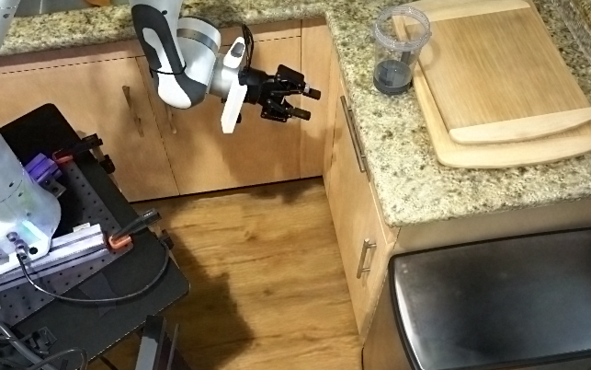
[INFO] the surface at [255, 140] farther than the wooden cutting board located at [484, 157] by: 0.671 m
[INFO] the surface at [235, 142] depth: 1.734 m
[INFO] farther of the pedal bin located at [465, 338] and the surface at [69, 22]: the surface at [69, 22]
